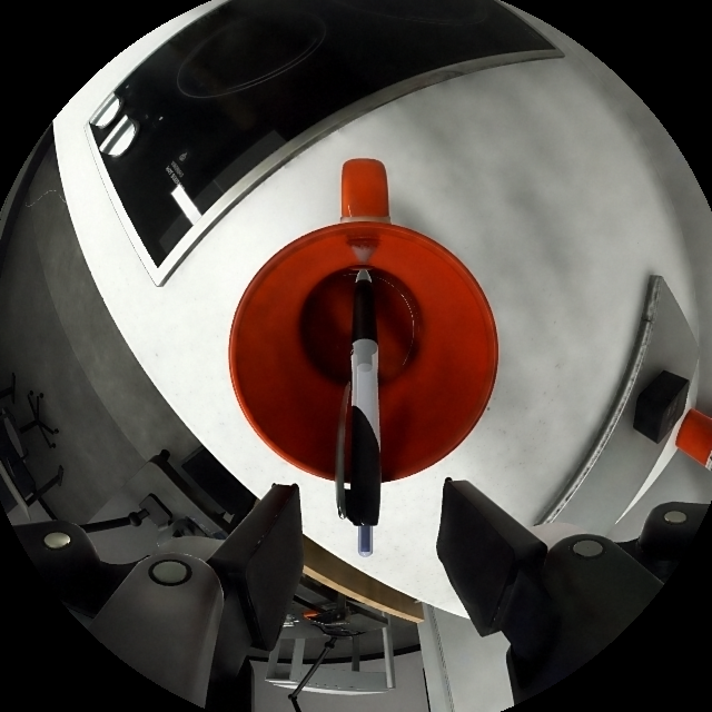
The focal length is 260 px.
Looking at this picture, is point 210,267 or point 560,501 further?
point 560,501

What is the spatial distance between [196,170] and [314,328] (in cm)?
15.0

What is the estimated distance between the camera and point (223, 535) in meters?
0.286

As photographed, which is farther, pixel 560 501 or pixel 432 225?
pixel 560 501

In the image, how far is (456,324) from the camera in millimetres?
98

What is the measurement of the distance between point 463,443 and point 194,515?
1.195 feet

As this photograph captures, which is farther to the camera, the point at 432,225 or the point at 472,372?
the point at 432,225

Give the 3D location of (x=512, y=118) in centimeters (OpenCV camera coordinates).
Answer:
(12.7, -19.2, 12.5)

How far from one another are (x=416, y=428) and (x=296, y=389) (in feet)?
0.186

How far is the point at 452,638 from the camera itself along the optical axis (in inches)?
12.15

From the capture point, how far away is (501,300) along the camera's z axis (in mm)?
163

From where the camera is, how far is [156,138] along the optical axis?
0.400 feet

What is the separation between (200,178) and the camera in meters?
0.136

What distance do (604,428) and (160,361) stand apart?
41.8cm

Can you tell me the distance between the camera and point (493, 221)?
149 millimetres

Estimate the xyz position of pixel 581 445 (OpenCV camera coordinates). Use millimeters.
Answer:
(235, 93, 194)

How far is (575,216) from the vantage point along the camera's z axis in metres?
0.143
